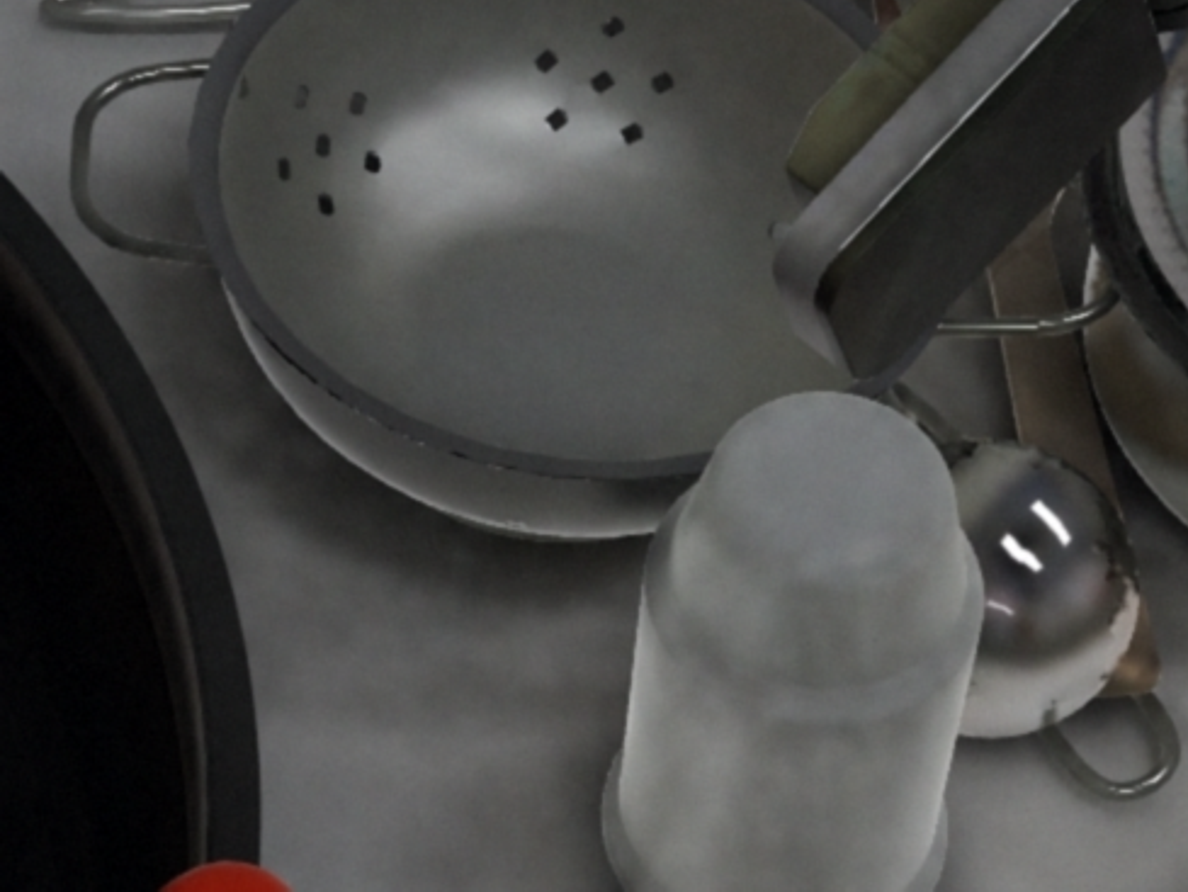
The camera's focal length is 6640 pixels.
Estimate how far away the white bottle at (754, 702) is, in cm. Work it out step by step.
Physical size ~ 3.9 cm
Edges: (631, 683), (956, 735)
Apparent size = sqrt((956 - 631)**2 + (735 - 683)**2) = 329 px
Depth = focal length * physical size / apparent size = 6640 * 3.9 / 329 = 78.7 cm
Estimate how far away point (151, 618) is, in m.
0.768
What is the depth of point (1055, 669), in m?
0.817
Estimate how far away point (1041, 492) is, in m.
0.816
